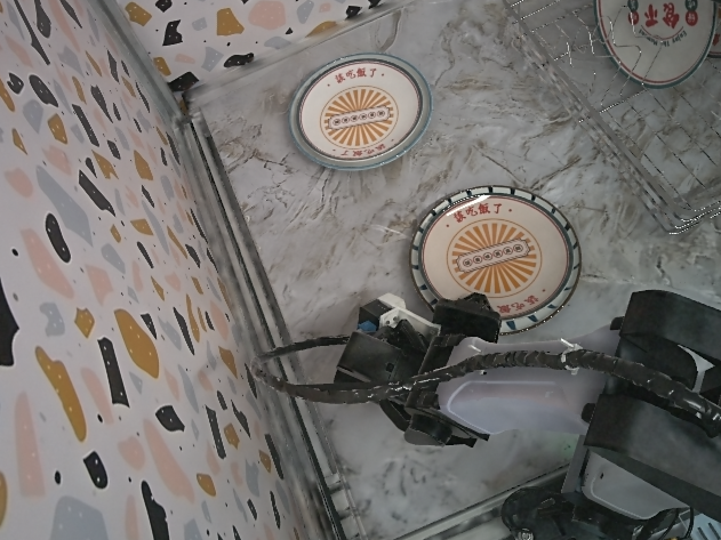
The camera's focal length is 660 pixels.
Question: How far away from the viewer does the silver wire dish rack at pixel (606, 127) sit (cm)?
Answer: It's about 76.3 centimetres away.

Question: Let me check the distance from the white plate at pixel (525, 280) to the spot at (600, 461). Report lengths in cm.
Answer: roughly 29.0 centimetres

Question: How far is the white plate at pixel (525, 280) from where the picture was taken (cm)?
Answer: Its depth is about 78.9 centimetres.

Question: whats closer to the camera the spot at (578, 202) or the spot at (56, 87)
Answer: Looks like the spot at (56, 87).

Question: Is the spot at (600, 461) nearer the camera than the spot at (307, 419) is? Reply YES or NO.
Answer: YES

